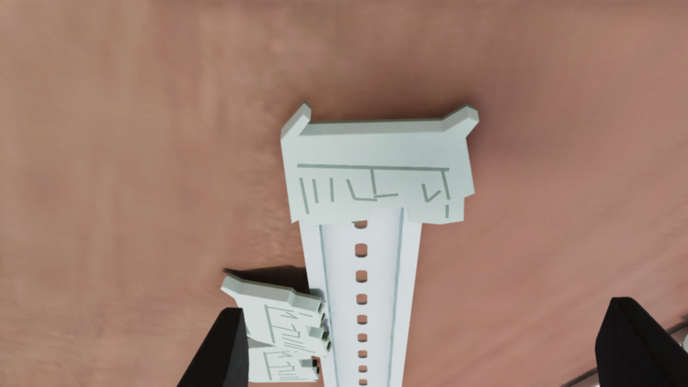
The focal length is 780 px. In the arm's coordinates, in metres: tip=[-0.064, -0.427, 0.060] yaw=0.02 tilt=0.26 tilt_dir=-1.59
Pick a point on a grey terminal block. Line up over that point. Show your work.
Grey terminal block: at (314, 160)
Spot straight below the gripper: (409, 27)
Error right in the picture: about -0.021 m
Error up in the picture: about -0.036 m
Picture right, in the arm's axes = (cos(yaw), sin(yaw)) = (cos(0.02), sin(0.02)) = (1.000, 0.020)
Picture up, in the arm's axes = (-sin(yaw), cos(yaw)) = (-0.020, 1.000)
Move = error right * picture right + error up * picture up = -0.021 * (1.000, 0.020) + (-0.036) * (-0.020, 1.000) = (-0.020, -0.036) m
New position = tip + move = (-0.064, -0.427) + (-0.020, -0.036) = (-0.084, -0.463) m
Length of the move = sqrt((-0.020)^2 + (-0.036)^2) = 0.041 m
Lined up before moving (within 0.02 m)? 0.041 >= 0.02, so no
